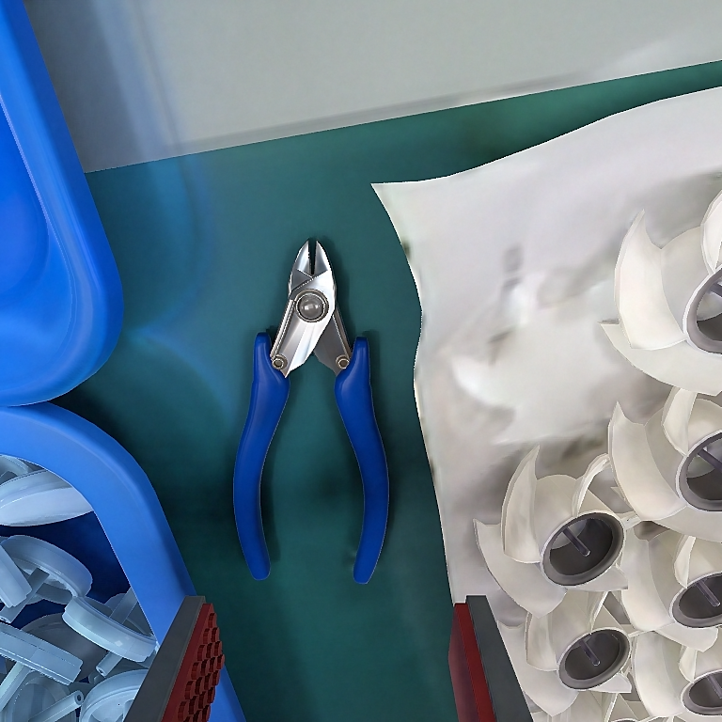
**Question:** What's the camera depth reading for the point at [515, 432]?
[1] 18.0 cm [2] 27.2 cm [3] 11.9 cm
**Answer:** 3

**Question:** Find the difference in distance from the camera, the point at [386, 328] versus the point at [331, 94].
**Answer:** 2.6 cm

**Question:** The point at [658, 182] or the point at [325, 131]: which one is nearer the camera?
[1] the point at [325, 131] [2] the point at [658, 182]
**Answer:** 2

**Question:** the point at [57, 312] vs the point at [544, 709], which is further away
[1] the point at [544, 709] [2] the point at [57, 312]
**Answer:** 1

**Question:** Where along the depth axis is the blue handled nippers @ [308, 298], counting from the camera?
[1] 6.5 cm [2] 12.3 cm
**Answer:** 2

